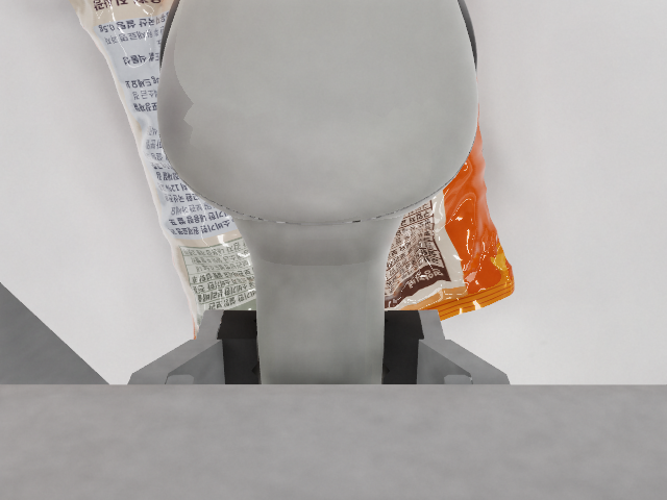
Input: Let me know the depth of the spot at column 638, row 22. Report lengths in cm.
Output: 34.5 centimeters
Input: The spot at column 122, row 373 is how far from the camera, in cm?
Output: 42.3 centimeters
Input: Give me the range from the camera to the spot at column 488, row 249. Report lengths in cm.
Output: 33.8 centimeters
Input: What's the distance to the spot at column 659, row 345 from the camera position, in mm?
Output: 413 millimeters
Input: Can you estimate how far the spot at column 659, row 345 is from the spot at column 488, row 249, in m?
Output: 0.139 meters
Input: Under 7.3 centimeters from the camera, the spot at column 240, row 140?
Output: no
